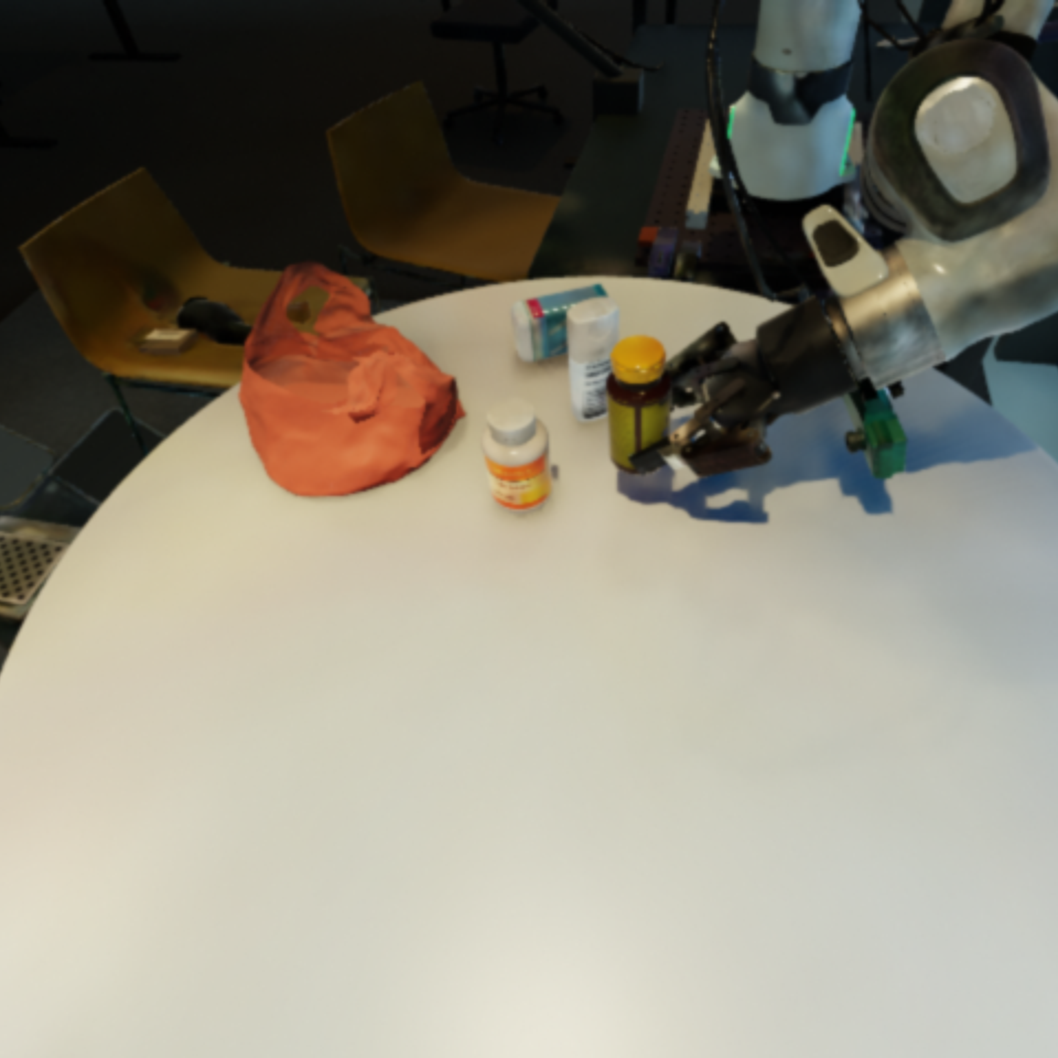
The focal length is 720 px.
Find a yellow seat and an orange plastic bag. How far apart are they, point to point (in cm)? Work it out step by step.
Yellow seat: at (450, 214), depth ≈ 170.5 cm
Orange plastic bag: at (340, 439), depth ≈ 64.3 cm
Gap in the image plane ≈ 66.5 cm
Depth gap = 170.5 - 64.3 = 106.2 cm
Straight-line distance = √(gap in the image plane² + depth gap²) = √(66.5² + 106.2²) = 125.3 cm
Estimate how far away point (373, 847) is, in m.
0.475
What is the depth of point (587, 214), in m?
1.036
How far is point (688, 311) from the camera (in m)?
0.801
